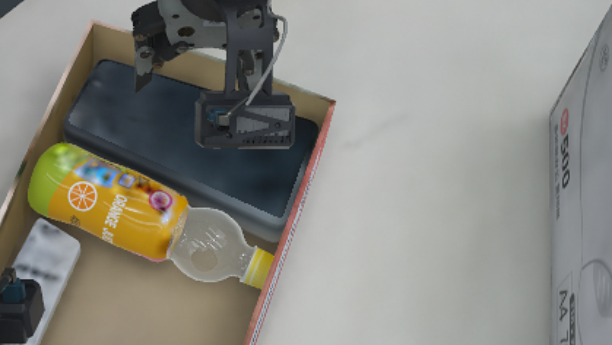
the juice bottle at [121, 203] physical width (inches):
2.4
the juice bottle at [121, 203] length estimate (inches):
7.7
